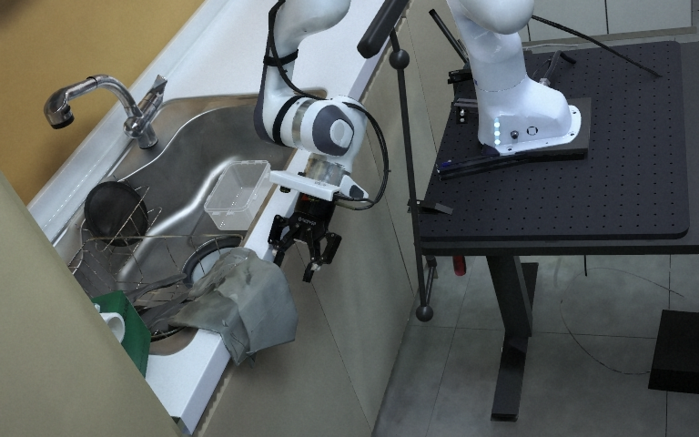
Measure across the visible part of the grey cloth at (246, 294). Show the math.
Real size ≈ 22.3 cm
Edge pixels: (214, 262), (293, 341)
Size in the image = sqrt((293 - 214)^2 + (341 - 262)^2) = 112 px
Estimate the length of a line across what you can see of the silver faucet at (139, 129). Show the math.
Real size ≈ 11.5 cm
Edge pixels: (138, 102), (141, 149)
Size in the image = sqrt((141 - 138)^2 + (149 - 102)^2) = 47 px
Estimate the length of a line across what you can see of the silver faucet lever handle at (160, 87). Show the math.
Real size ≈ 7.2 cm
Edge pixels: (151, 102), (166, 79)
Size in the image = sqrt((166 - 151)^2 + (102 - 79)^2) = 27 px
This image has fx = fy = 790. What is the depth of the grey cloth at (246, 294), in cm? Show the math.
Depth = focal length * real size / size in the image = 790 * 22.3 / 112 = 157.3 cm
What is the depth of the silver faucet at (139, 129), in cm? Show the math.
Depth = focal length * real size / size in the image = 790 * 11.5 / 47 = 193.3 cm
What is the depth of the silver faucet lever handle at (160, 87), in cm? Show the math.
Depth = focal length * real size / size in the image = 790 * 7.2 / 27 = 210.7 cm
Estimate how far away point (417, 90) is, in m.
2.43
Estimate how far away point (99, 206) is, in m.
1.85
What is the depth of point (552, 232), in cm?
152.1
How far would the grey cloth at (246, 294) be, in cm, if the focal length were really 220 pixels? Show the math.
Depth = focal length * real size / size in the image = 220 * 22.3 / 112 = 43.8 cm
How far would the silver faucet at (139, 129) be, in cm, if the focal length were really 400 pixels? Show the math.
Depth = focal length * real size / size in the image = 400 * 11.5 / 47 = 97.9 cm
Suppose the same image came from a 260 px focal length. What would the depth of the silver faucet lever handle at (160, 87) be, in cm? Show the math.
Depth = focal length * real size / size in the image = 260 * 7.2 / 27 = 69.3 cm
